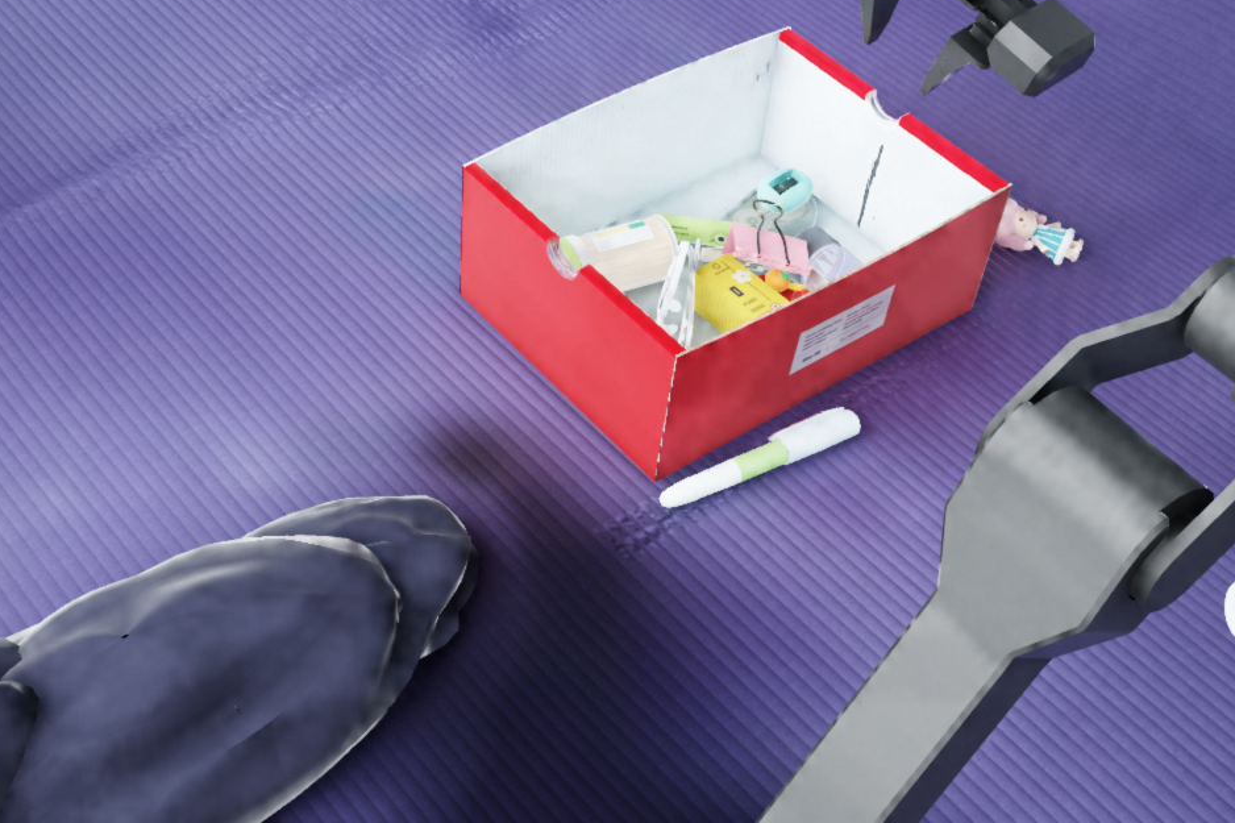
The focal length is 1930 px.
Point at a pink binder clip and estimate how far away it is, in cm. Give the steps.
Position in the image: (751, 252)
Opposite edges: (730, 225), (806, 251)
Span in the image = √((806 − 730)² + (251 − 225)²) = 80 px
True span ≈ 5.1 cm
Depth = focal length × true span / span in the image = 1930 × 5.1 / 80 = 123.0 cm
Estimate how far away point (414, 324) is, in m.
1.225
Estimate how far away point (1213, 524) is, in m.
0.657
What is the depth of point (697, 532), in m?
1.107
